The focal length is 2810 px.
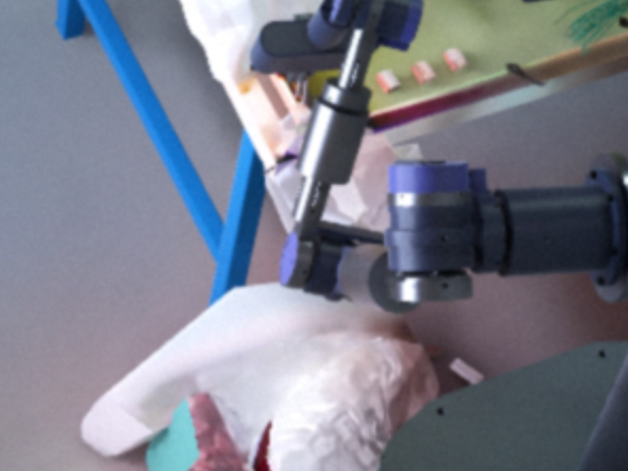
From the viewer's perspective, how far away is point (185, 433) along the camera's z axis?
173.63 inches

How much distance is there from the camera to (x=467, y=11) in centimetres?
411.2

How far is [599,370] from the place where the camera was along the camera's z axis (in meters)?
4.245

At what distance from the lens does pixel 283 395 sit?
4466 mm

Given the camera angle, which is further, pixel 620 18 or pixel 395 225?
pixel 620 18

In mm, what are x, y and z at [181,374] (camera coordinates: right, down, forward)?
(-210, 220, 4453)

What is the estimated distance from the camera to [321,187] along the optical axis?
3542 mm

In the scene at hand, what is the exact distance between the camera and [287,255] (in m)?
3.598

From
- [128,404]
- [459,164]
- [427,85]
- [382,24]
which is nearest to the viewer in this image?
[459,164]

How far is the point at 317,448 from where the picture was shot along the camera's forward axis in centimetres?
439.1

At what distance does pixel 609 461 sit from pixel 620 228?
68.9 cm

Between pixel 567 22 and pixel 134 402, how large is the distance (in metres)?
0.926

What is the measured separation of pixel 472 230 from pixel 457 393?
101.1cm

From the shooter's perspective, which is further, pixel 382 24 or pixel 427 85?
pixel 427 85

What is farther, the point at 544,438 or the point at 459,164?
the point at 544,438

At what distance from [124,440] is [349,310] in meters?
0.424

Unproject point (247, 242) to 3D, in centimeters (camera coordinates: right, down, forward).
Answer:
(-10.6, 1.2, 446.4)

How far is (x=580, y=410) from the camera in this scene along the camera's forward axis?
4.201 m

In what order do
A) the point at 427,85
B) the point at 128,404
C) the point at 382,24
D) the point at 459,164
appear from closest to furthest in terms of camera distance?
the point at 459,164 < the point at 382,24 < the point at 427,85 < the point at 128,404

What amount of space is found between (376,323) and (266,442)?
312 millimetres

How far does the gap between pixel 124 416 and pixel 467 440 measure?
1.985 feet

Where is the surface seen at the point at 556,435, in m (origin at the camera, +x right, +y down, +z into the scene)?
(0.360, 0.297, 4.170)

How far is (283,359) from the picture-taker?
14.680 feet
